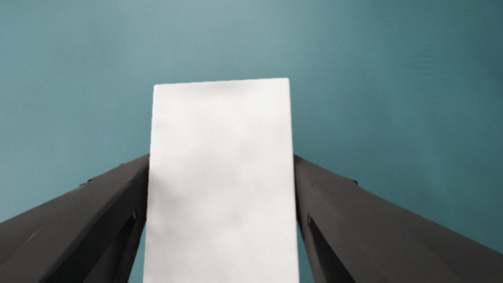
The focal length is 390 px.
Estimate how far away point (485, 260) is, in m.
0.067
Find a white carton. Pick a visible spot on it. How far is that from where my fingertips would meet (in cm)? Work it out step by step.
Where the fingertips would meet: pixel (221, 162), depth ≈ 13.0 cm
White carton: pixel (198, 135), depth ≈ 12.4 cm
Forward = object depth − fingertip depth = 12.4 − 13.0 = -0.6 cm
Right of the fingertips ≈ -0.7 cm
Down from the fingertips ≈ -0.9 cm
Straight-line distance = √(forward² + right² + down²) = √((-0.6)² + (-0.7)² + (-0.9)²) = 1.3 cm
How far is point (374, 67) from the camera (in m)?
0.239
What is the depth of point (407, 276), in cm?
6.3
